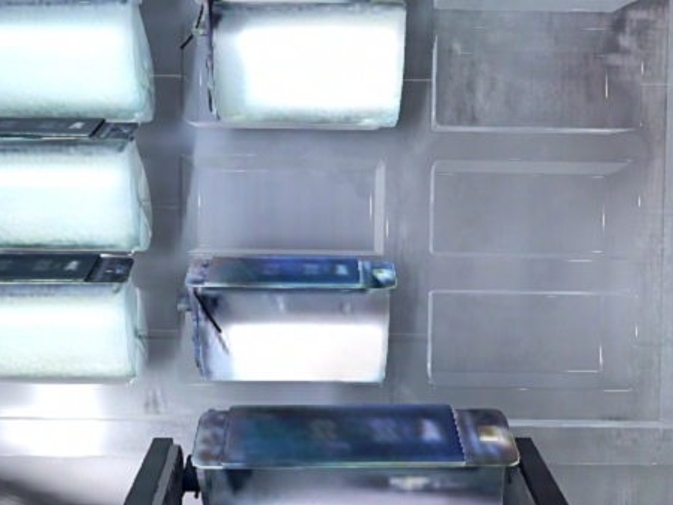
> Check the wrist cam and decide if the hand goes up or down to aim at the module seen at [23, 180].
Options: up | down
up
> Determine the axial distance between the fingertips and the module seen at [23, 180].
Options: 9.2 cm | 15.4 cm | 5.5 cm | 25.8 cm
9.2 cm
> Please report the left/right offset of the module seen at [23, 180] from the gripper.
Options: 10.9 cm right | 10.9 cm left
10.9 cm left
